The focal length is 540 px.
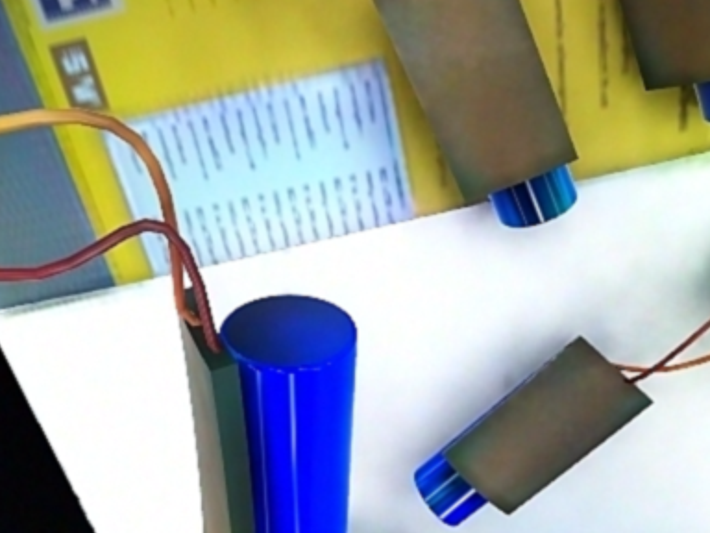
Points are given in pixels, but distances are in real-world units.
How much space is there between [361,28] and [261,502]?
0.111 metres

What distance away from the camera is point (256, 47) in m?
0.133

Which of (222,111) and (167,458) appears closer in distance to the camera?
(222,111)

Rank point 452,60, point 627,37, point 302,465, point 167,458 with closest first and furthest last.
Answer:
point 302,465 < point 452,60 < point 627,37 < point 167,458

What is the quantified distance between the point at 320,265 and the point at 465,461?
7.1cm

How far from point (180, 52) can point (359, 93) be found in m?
0.047

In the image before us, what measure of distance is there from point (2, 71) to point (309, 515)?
0.130m

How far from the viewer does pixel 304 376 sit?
0.069 meters

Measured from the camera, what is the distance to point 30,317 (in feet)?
0.499

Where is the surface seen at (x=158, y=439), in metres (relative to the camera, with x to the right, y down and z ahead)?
(-0.066, 0.057, 0.174)

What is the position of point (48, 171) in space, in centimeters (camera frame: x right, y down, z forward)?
(-8.5, -2.6, 13.9)

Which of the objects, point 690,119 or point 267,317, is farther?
point 690,119

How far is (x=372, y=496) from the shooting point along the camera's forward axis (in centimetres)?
19.1

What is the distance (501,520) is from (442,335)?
80 millimetres

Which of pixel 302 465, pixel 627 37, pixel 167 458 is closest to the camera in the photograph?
pixel 302 465

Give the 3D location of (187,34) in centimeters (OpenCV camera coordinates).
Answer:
(-4.3, -5.9, 13.0)

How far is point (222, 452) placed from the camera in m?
0.068

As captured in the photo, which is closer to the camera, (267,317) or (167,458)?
(267,317)

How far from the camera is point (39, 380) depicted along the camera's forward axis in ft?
0.527

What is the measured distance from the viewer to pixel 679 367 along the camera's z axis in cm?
14.7

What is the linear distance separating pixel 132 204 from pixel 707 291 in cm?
17.0

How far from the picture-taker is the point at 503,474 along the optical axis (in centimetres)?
16.3

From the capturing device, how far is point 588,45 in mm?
143
